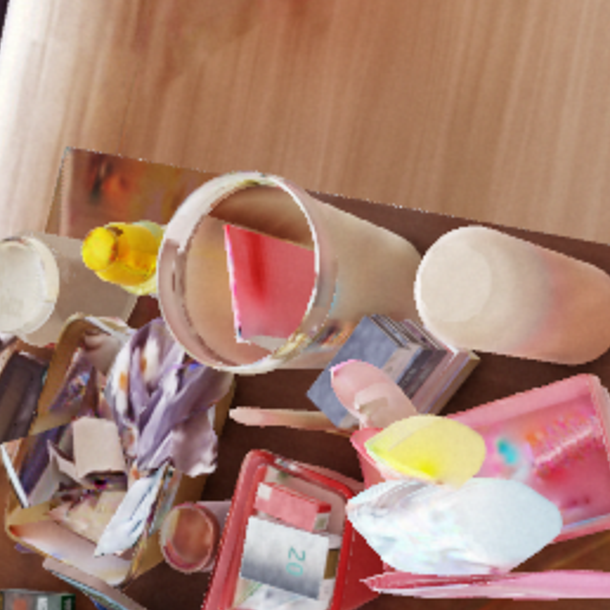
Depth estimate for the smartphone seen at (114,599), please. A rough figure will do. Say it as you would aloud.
One hundred twenty-four centimetres.

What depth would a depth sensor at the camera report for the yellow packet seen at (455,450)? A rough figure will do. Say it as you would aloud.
Eighty-eight centimetres.

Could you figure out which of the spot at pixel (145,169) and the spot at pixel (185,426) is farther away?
The spot at pixel (145,169).

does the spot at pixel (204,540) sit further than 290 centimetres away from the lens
No.

